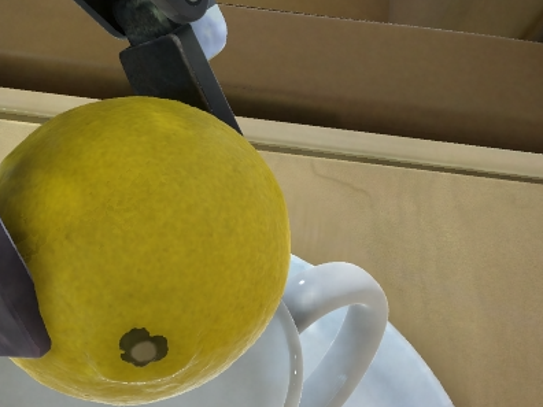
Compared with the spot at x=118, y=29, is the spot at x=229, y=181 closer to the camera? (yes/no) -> Yes.
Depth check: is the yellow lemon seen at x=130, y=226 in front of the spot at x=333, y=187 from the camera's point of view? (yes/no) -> Yes.
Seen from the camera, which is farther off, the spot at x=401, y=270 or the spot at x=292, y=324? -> The spot at x=401, y=270.
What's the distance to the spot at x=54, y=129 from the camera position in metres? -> 0.199 m.
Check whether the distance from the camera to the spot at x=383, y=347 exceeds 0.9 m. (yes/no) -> No.
